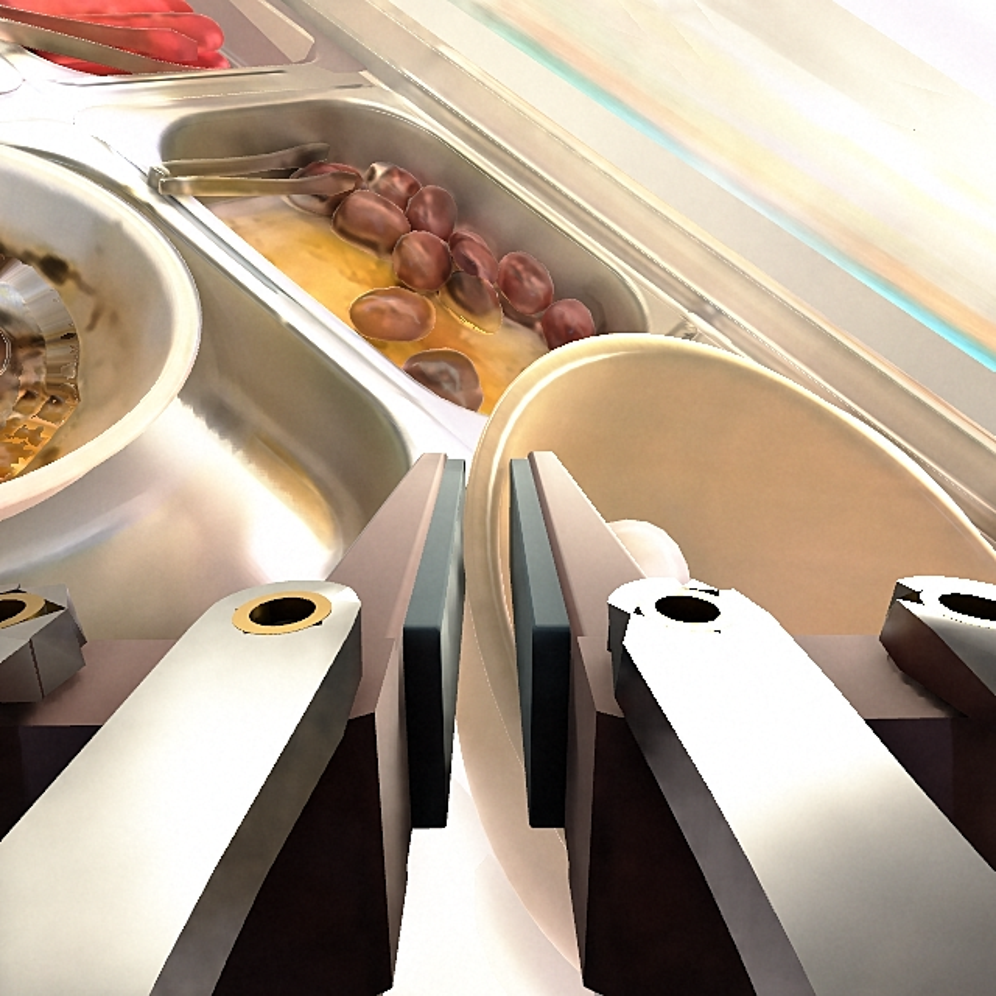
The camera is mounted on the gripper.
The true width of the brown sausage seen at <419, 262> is 0.045 m.
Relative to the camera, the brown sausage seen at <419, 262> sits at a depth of 0.474 m.
